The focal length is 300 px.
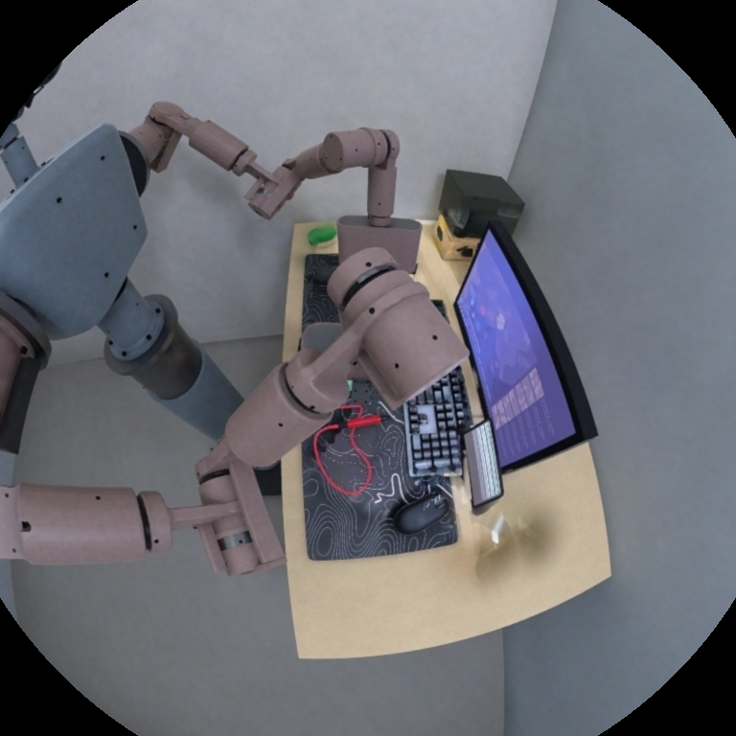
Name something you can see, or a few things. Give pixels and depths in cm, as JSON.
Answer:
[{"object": "black case", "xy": [461, 195], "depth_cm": 70.4}, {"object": "black monitor", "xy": [519, 366], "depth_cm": 45.8}, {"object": "phone", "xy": [485, 464], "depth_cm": 52.6}, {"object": "cardboard box", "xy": [456, 252], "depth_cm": 87.3}]

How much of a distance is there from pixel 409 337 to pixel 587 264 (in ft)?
2.254

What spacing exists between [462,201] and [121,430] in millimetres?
1958

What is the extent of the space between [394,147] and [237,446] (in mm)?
445

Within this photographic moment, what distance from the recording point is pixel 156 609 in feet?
2.809

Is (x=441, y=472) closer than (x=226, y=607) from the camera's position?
Yes

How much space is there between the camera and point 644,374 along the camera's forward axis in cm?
43.2

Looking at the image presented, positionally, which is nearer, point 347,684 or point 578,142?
point 578,142

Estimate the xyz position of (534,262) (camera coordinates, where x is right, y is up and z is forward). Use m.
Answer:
(0.519, 0.331, 0.795)

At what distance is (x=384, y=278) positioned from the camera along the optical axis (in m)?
0.192

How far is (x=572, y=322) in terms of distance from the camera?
2.171ft

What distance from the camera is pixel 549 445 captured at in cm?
37.6

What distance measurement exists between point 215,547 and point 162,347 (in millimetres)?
364

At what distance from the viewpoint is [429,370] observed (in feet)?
0.582

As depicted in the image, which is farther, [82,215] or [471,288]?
[471,288]

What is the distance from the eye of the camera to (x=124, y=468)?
1189 millimetres

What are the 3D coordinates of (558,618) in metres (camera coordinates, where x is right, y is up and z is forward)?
(0.619, -0.815, 0.585)

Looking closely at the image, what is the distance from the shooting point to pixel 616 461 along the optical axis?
19.90 inches
